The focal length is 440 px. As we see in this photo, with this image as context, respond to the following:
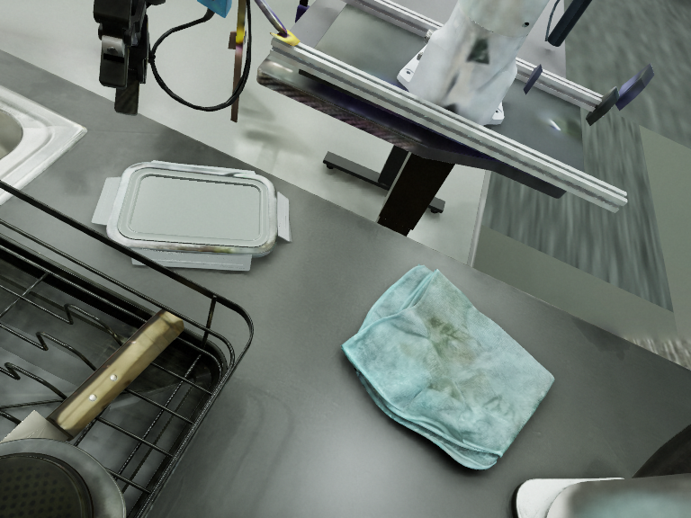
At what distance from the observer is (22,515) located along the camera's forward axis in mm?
189

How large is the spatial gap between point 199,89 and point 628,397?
196.2 cm

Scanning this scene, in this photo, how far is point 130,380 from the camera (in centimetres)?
32.6

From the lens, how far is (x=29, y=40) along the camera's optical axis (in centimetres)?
183.4

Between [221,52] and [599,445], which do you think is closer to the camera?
[599,445]

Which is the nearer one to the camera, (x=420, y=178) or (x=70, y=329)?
(x=70, y=329)

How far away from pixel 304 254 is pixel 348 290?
6.8cm

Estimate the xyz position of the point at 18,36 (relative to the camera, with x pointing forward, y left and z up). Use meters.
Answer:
(1.829, 1.366, 0.930)

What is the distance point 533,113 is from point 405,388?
1.883 ft

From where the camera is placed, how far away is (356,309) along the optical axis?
504mm

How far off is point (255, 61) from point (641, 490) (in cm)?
228.1

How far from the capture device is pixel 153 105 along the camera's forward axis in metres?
1.817

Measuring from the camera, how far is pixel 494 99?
2.189ft

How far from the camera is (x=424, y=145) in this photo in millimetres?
687

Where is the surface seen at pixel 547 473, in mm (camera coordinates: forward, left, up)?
(456, -210, -223)

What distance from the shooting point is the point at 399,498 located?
402mm

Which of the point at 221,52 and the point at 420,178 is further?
the point at 221,52
